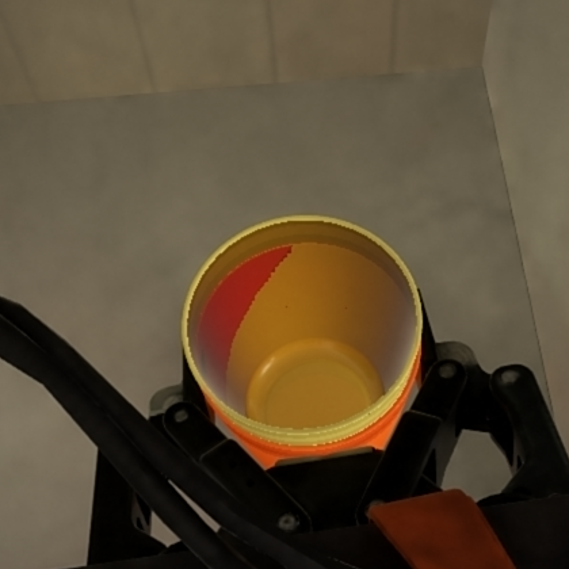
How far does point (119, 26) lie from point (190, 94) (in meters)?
0.055

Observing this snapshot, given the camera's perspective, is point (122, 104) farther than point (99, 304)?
Yes

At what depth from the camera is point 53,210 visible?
0.497 metres

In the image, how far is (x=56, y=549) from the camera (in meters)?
0.412

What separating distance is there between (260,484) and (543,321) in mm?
196

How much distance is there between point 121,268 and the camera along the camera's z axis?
478 millimetres

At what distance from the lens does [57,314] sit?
0.467 m

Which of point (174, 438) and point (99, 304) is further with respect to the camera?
point (99, 304)

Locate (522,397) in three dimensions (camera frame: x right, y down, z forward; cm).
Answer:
(7.3, 3.5, 30.0)

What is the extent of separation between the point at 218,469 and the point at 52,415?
0.173 metres

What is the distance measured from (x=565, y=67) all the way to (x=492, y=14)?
134 mm

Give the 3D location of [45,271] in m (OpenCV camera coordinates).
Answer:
(-0.115, -0.006, 0.479)

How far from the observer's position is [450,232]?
47.7 centimetres

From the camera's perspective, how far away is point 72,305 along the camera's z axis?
46.9cm

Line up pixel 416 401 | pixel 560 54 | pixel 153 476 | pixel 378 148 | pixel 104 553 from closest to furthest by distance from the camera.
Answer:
pixel 153 476
pixel 104 553
pixel 416 401
pixel 560 54
pixel 378 148

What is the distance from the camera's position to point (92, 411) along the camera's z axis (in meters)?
0.167

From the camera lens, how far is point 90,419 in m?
0.166
